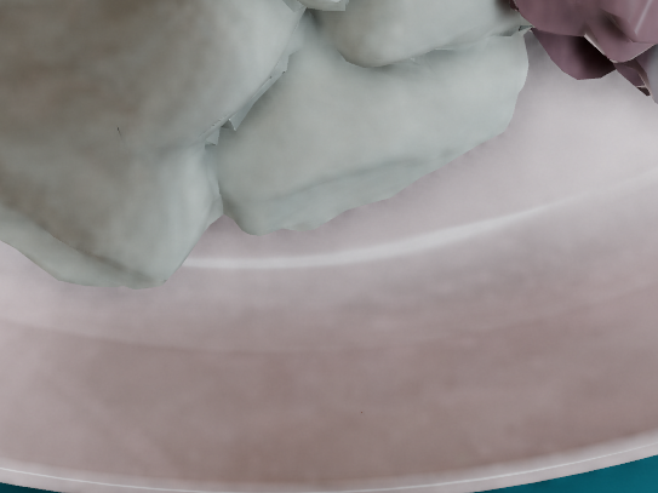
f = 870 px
Pixel 200,253 has a depth from the camera of 82mm.
The camera sees pixel 368,487 at a depth of 65mm.
The camera is separated from pixel 486,301 by 80mm.
Pixel 36,330 sits 77mm from the camera.
Along the camera's viewing axis, pixel 258,486 is 66mm out.
